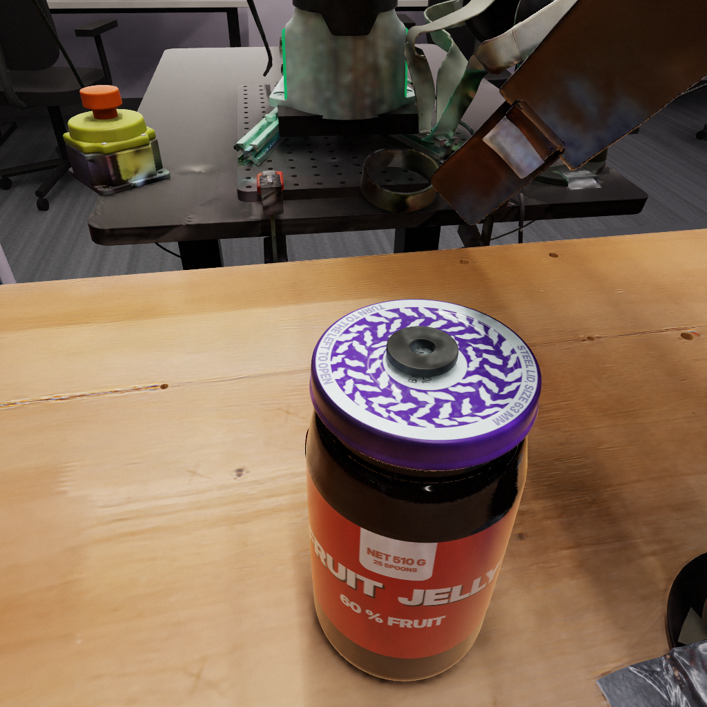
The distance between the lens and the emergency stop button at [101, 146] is 587 mm.
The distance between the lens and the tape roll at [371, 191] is 585 mm.
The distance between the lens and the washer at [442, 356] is 156 mm.
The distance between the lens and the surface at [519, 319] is 410 mm.
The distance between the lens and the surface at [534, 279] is 455 mm.
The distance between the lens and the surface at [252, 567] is 253 mm.
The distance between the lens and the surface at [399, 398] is 150 mm.
